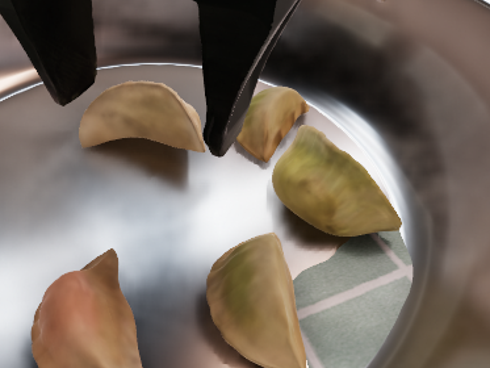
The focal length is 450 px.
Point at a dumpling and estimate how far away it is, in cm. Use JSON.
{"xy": [262, 318], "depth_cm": 12.6}
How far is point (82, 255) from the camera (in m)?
0.154
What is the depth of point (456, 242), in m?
0.158
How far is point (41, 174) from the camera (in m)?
0.182
